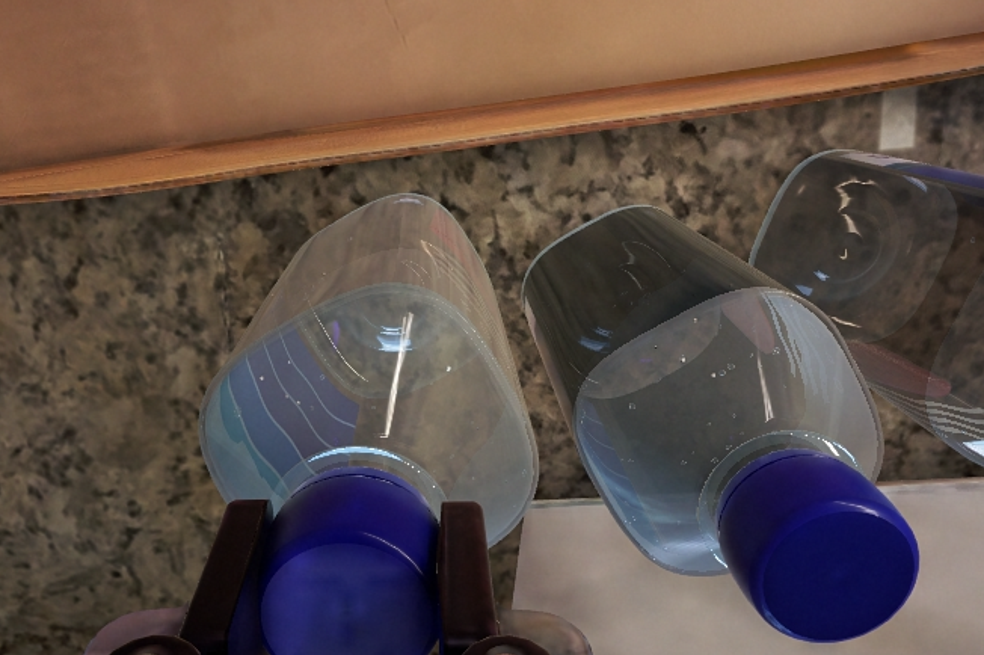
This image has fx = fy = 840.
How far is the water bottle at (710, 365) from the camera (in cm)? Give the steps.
Physical span ≈ 6.0 cm
Edge pixels: (576, 446), (813, 304)
Span in pixels = √((813 - 576)² + (446 - 304)²) = 276 px
Depth = focal length × physical span / span in pixels = 840 × 6.0 / 276 = 18.3 cm
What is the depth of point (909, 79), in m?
0.249
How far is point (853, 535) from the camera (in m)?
0.140
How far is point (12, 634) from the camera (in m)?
0.363
